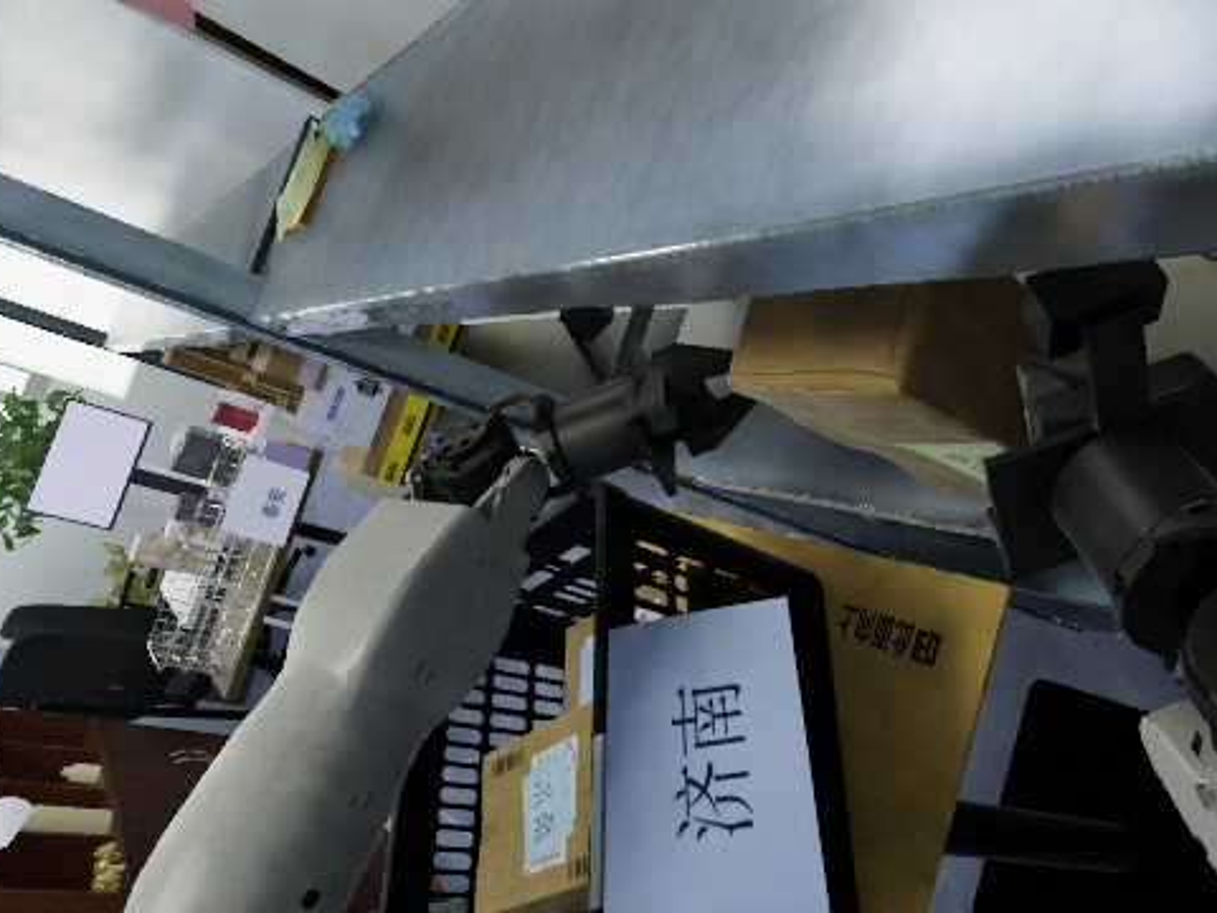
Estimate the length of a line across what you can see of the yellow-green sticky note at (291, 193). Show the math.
True size ≈ 7.9 cm
Edge pixels: (276, 229), (314, 139)
Size in the image = √((314 - 276)² + (229 - 139)²) = 98 px
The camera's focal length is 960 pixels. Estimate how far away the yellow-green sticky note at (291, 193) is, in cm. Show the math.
Depth = focal length · true size / size in the image = 960 · 7.9 / 98 = 77.4 cm
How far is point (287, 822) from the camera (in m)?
0.504
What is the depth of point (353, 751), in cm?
53.1
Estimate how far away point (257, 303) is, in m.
0.761
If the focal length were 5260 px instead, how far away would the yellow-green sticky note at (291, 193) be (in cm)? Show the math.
Depth = focal length · true size / size in the image = 5260 · 7.9 / 98 = 424.0 cm
